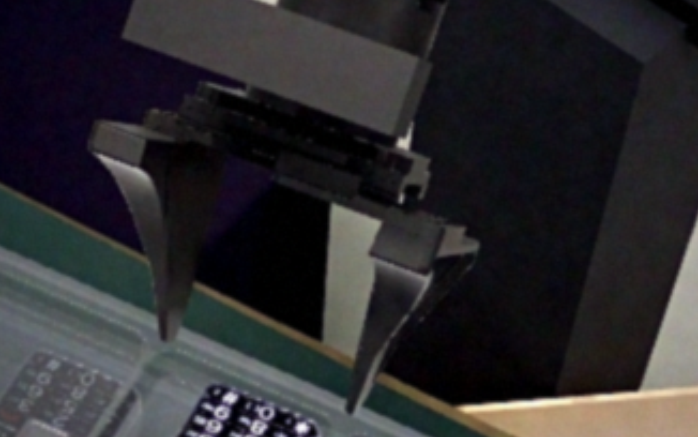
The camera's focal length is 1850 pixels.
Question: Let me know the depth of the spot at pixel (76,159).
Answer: 137.2cm

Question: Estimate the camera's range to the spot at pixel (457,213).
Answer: 115.1cm

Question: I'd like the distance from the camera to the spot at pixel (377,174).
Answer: 61.4cm

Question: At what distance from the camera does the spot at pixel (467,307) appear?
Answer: 120.9cm

